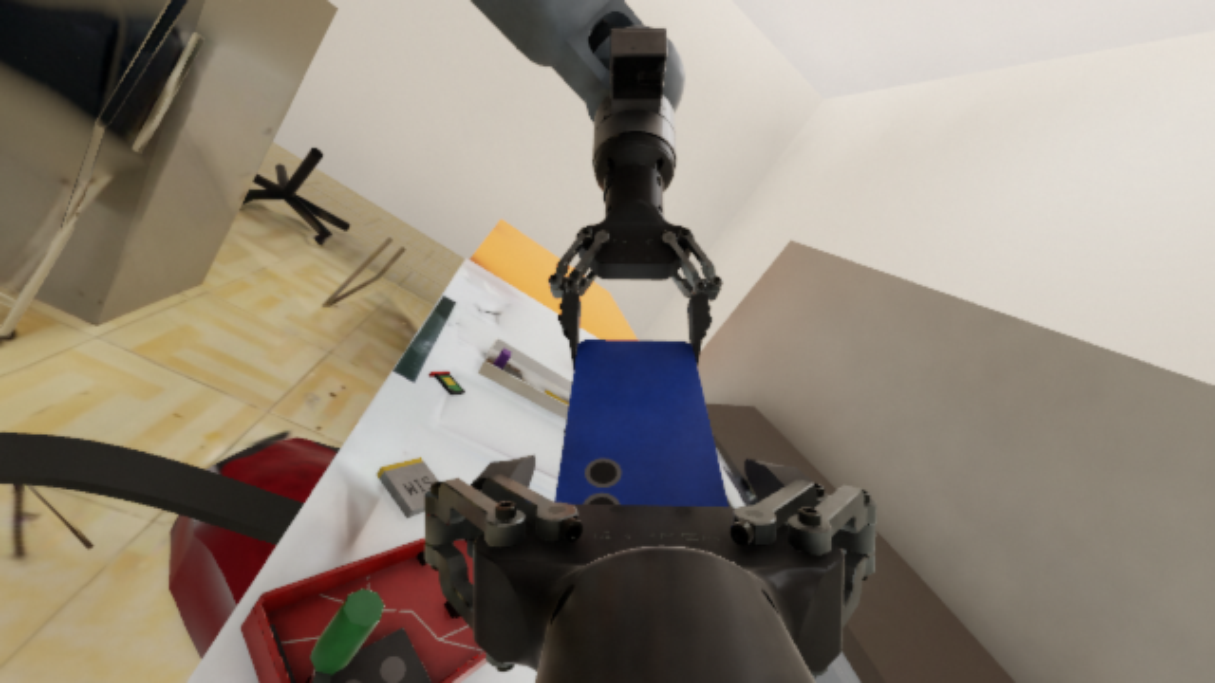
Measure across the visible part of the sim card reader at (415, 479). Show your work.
True span ≈ 3.9 cm
Opposite edges: (391, 497), (430, 469)
Apparent span = √((430 - 391)² + (497 - 469)²) = 48 px
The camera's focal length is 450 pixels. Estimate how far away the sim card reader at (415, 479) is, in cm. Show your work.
Depth = focal length · true span / apparent span = 450 · 3.9 / 48 = 36.6 cm
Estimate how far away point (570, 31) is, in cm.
38.7
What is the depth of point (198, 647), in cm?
74.0
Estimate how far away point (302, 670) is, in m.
0.21
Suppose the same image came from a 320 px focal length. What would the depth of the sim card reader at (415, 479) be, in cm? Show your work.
Depth = focal length · true span / apparent span = 320 · 3.9 / 48 = 26.0 cm
